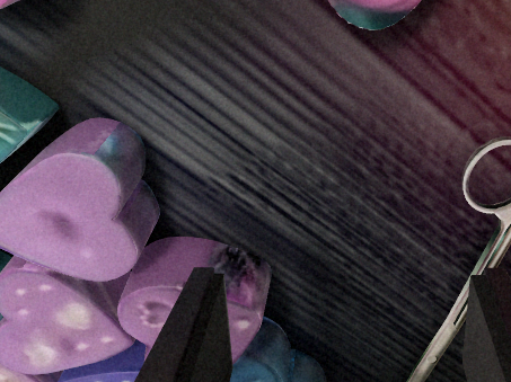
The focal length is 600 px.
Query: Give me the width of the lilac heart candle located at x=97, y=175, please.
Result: 38 millimetres
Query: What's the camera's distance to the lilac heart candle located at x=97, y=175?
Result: 152 millimetres
